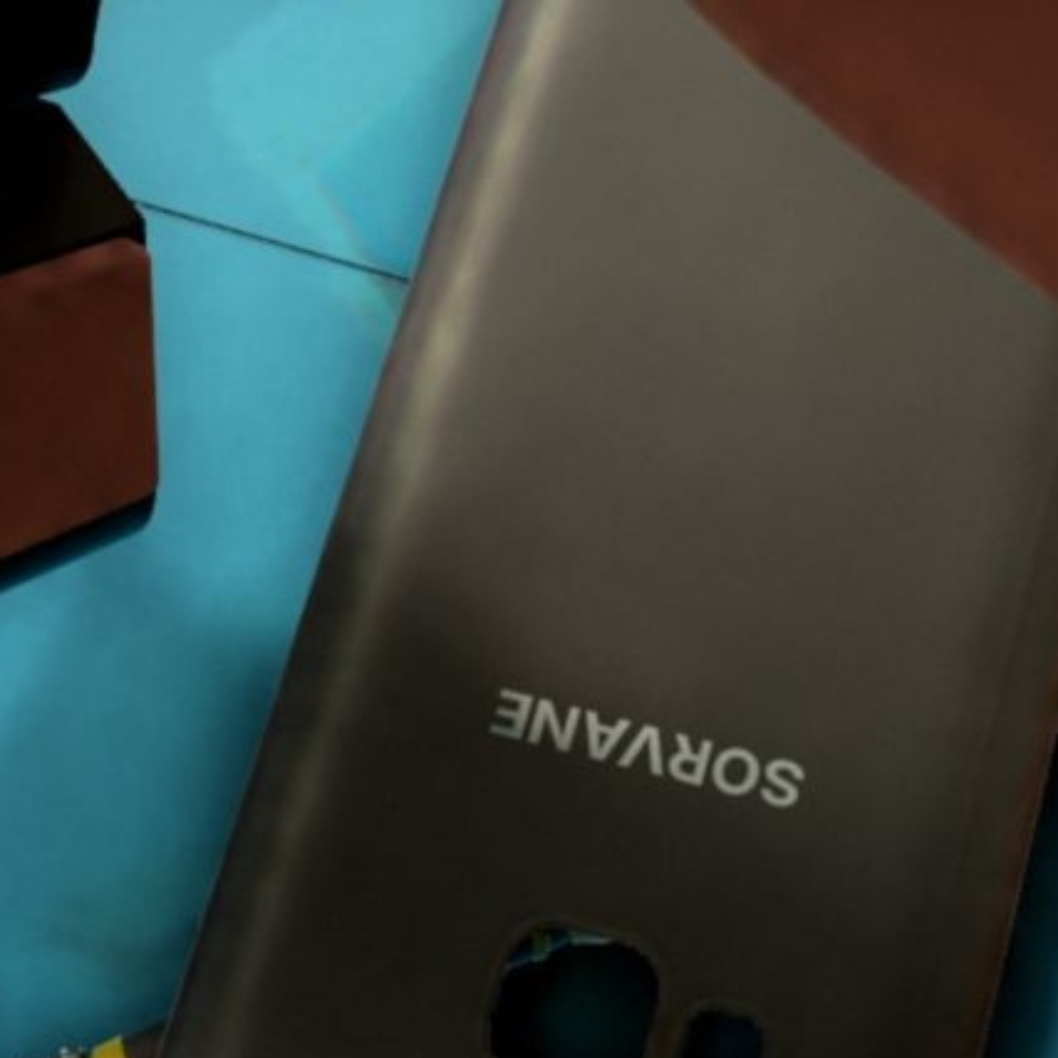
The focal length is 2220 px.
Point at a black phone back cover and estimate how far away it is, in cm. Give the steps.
Position in the image: (707, 561)
Opposite edges: (305, 605), (1035, 817)
Apparent span = √((1035 − 305)² + (817 − 605)²) = 760 px
Physical span ≈ 5.3 cm
Distance from the camera = focal length × physical span / apparent span = 2220 × 5.3 / 760 = 15.5 cm
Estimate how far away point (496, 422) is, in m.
0.161
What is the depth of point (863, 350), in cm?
16.1
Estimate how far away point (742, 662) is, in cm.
15.5
